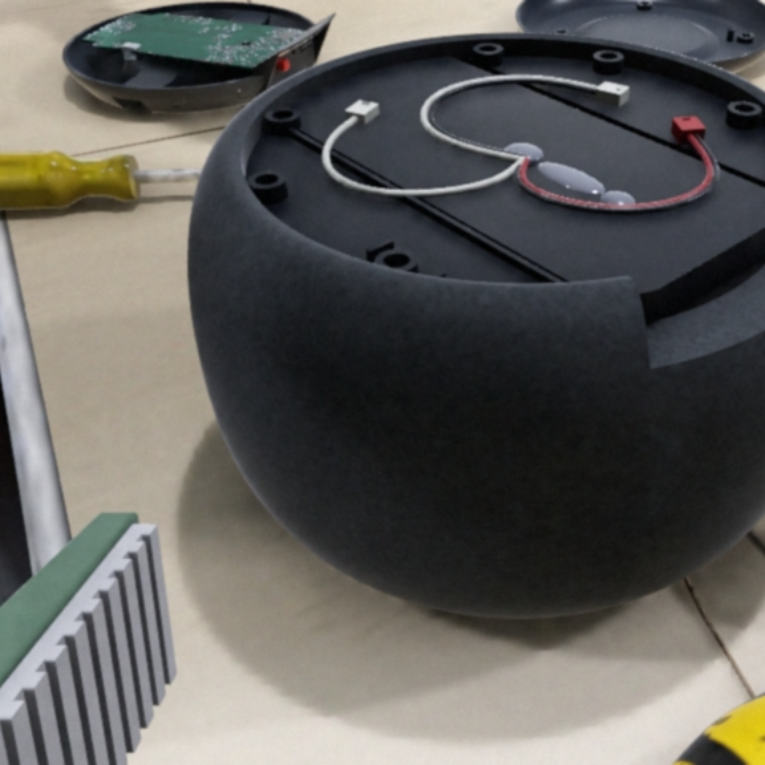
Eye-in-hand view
**Seen from my wrist camera, is the black lid at pixel (178,71) above or below my line, and how far?**
60 mm up

**The black lid at pixel (178,71) is to the right of the end effector, true? (Y/N)**
N

**With 300 mm more along my pointing direction, would I still be short of the black lid at pixel (178,71)? (Y/N)**
Y

**How much does the wrist need to advance for the fingertips to be even with pixel (735,130)?**
125 mm

**Operator question: how far should I jog the arm left/right and up/down to center on pixel (735,130)?**
57 mm to the right and 48 mm up

**How deep is pixel (591,513) relative to the fingertips, in the gripper's pointing direction?**
49 mm

**Can you confirm pixel (591,513) lies to the right of the end effector? (Y/N)**
Y

